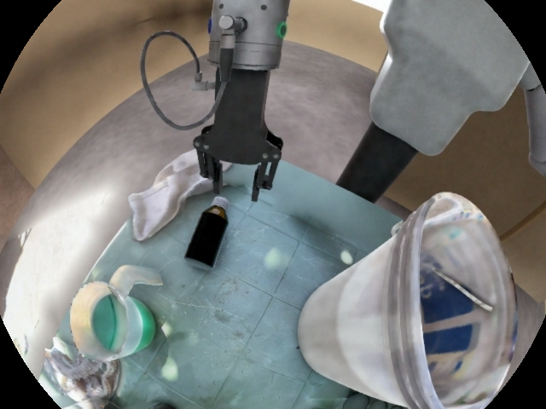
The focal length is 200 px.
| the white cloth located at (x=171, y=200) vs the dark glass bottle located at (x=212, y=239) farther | the white cloth |
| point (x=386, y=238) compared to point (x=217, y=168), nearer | point (x=217, y=168) |
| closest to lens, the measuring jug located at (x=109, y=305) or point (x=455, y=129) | the measuring jug located at (x=109, y=305) |
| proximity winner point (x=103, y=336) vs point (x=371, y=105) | point (x=103, y=336) |
